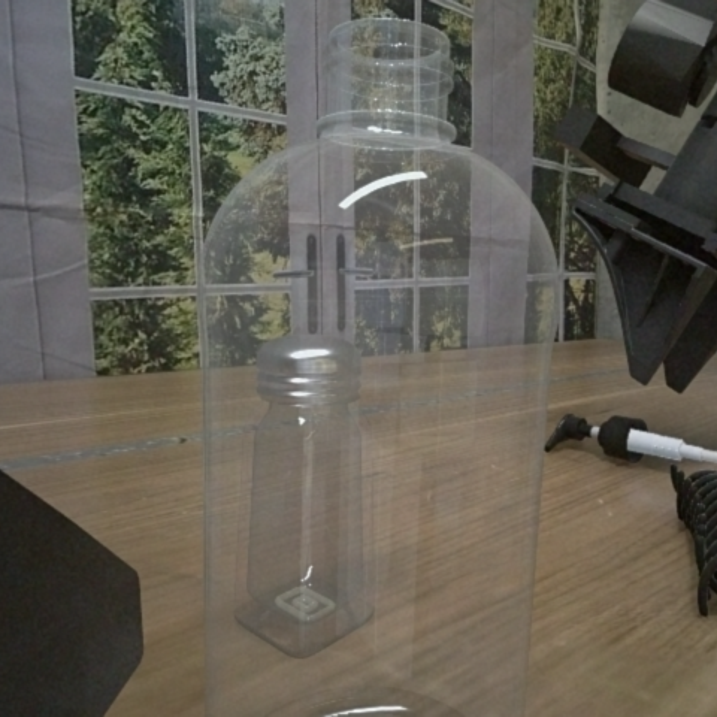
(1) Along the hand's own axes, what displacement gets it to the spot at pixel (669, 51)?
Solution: 0.156m to the right; 0.176m up; 0.329m forward
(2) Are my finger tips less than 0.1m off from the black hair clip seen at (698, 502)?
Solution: no
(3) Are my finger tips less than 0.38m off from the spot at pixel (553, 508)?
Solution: yes
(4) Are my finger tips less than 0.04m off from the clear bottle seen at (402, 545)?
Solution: yes
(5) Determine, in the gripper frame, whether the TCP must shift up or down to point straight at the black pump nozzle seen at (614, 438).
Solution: down
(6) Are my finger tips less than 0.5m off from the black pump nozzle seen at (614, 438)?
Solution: yes
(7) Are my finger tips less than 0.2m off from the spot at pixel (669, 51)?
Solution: no
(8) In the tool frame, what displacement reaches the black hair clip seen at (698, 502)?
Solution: 0.126m to the right; 0.060m down; 0.194m forward
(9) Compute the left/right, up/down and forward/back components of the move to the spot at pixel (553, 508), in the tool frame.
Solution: 0.075m to the right; 0.084m down; 0.249m forward
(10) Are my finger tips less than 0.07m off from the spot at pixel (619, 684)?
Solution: no
